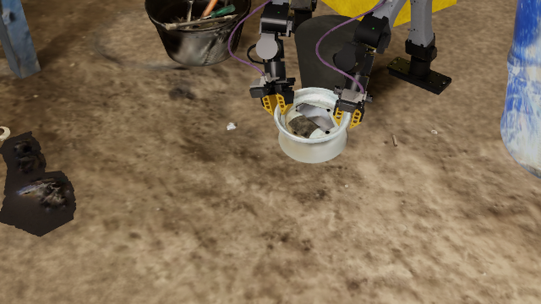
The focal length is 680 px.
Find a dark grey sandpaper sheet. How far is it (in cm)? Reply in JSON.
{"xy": [300, 123], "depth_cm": 180.7}
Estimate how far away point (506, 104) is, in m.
1.877
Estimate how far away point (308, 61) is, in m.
1.888
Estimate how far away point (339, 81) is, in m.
1.907
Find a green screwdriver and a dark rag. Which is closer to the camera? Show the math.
Green screwdriver: at (226, 9), depth ≈ 227.3 cm
Dark rag: at (34, 195), depth ≈ 176.1 cm
Compare the depths: 176.1 < 227.3
Answer: dark rag
